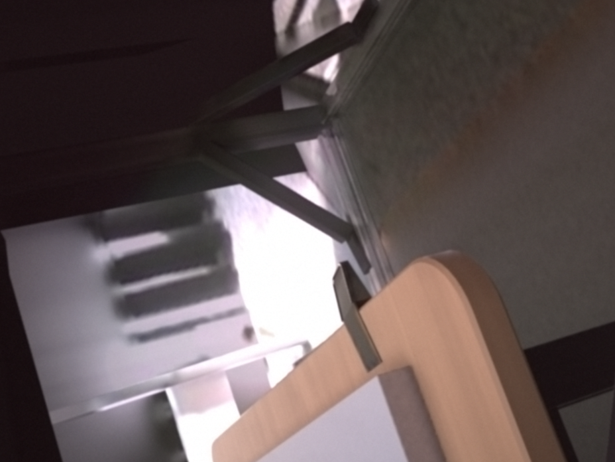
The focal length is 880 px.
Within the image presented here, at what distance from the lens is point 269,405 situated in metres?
0.675

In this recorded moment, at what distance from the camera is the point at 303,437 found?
0.551m

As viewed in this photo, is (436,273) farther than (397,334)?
No

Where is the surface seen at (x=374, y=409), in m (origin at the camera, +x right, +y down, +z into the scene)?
(0.034, 0.089, 0.436)

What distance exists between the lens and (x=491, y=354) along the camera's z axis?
1.202 feet

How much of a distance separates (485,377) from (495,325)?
0.073 ft

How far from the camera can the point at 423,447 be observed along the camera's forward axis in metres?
0.418

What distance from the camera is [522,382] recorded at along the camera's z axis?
366 mm

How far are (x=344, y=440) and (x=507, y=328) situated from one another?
14.8cm

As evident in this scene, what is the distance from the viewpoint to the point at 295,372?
600 millimetres

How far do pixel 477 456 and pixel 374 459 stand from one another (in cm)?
7.5

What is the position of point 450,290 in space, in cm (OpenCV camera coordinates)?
(6.2, 2.6, 38.2)

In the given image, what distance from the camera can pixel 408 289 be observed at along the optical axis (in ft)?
1.374

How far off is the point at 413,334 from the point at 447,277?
0.051m

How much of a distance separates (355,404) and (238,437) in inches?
13.85

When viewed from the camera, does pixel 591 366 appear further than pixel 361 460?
No

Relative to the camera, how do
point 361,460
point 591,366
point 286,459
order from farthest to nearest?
point 286,459 > point 361,460 > point 591,366

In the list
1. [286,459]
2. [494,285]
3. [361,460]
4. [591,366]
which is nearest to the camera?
[494,285]

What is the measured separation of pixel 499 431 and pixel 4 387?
1.077 ft

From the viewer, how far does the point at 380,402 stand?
0.429 meters

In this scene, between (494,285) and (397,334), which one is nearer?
(494,285)

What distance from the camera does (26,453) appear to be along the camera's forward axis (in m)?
0.068

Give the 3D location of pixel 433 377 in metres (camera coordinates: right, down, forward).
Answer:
(0.060, 0.069, 0.413)
